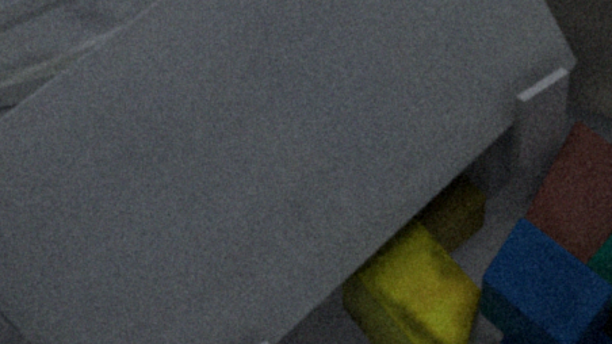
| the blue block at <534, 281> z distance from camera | 29.8 centimetres. |
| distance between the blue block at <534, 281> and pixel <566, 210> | 6.0 centimetres. |
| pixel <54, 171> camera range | 28.3 centimetres. |
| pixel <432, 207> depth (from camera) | 36.2 centimetres. |
